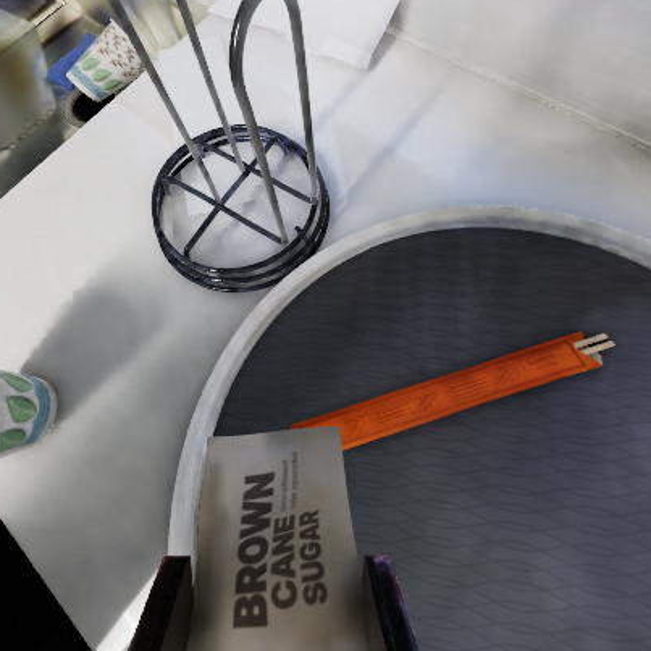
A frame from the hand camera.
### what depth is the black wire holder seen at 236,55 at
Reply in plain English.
I'd say 124 millimeters.

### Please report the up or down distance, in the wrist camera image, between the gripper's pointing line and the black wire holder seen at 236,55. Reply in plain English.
Approximately 154 millimeters up.

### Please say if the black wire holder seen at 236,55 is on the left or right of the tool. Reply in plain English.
Left, judging by the image.

